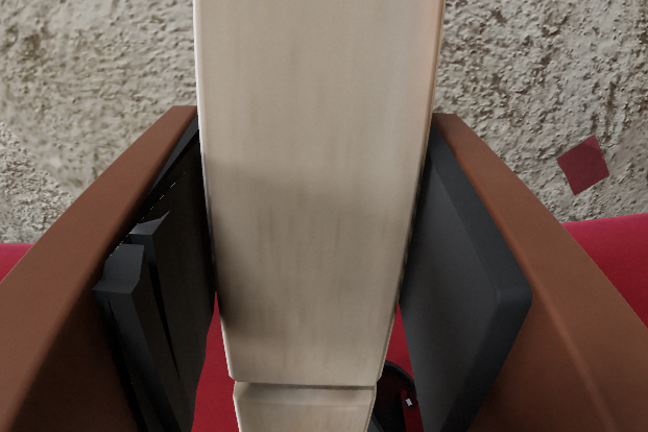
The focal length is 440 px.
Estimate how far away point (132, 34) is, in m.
0.46
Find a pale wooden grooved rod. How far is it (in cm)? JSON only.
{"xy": [295, 36], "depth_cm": 4.1}
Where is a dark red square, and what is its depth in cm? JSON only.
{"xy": [585, 162], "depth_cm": 54.2}
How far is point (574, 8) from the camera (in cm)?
44.4
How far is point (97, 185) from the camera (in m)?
0.04
